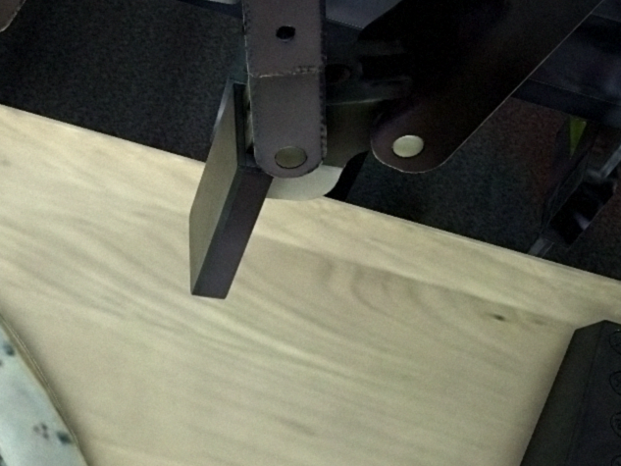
**Question:** From this vantage point, how far off is point (162, 300) in millimeters?
**Answer:** 410

**Question:** Tell me how far into the scene point (157, 208) sits, measured from the camera. [millimeters]
**Answer:** 426

**Question:** Could you estimate how far point (372, 307) is from the camera in millimeters?
**Answer:** 428

**Question:** Say the depth of point (116, 221). [millimeters]
**Answer:** 420

**Question:** Guess how far point (278, 392) is from the lens. [millimeters]
**Answer:** 404

